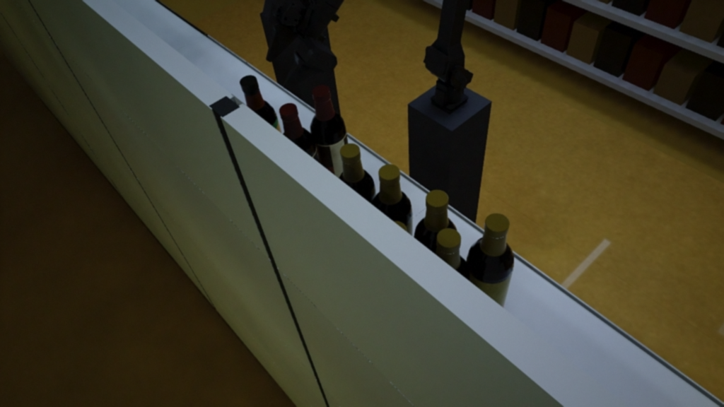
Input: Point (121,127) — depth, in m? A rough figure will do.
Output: 1.2
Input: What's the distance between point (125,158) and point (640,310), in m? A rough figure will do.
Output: 2.0
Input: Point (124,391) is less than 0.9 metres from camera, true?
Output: No.
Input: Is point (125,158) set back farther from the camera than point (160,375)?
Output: No.
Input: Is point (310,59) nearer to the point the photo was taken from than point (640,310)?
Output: Yes.
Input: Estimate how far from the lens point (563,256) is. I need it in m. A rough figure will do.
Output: 2.3
